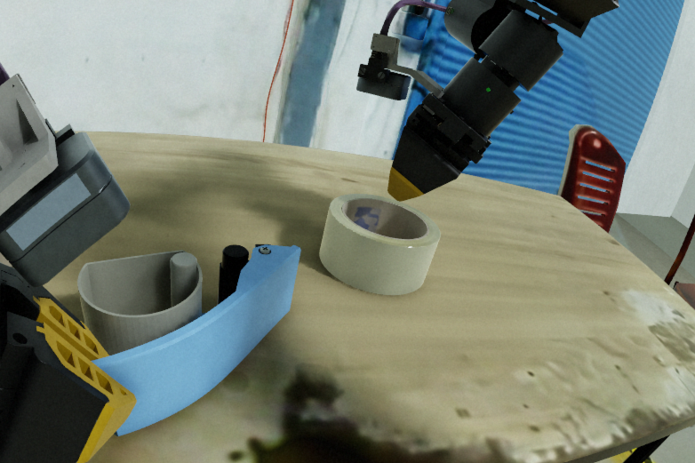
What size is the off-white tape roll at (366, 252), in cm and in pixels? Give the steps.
Real span ≈ 9.6 cm
Edge pixels: (325, 227), (431, 262)
Apparent span = √((431 - 325)² + (262 - 227)²) = 112 px
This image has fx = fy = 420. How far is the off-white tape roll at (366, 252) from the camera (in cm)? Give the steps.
Distance = focal length × real span / apparent span = 420 × 9.6 / 112 = 36.0 cm
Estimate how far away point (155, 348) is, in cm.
17.6
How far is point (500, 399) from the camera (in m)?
0.28
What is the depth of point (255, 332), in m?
0.26
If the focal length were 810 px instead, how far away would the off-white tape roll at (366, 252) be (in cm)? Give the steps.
Distance = focal length × real span / apparent span = 810 × 9.6 / 112 = 69.4 cm
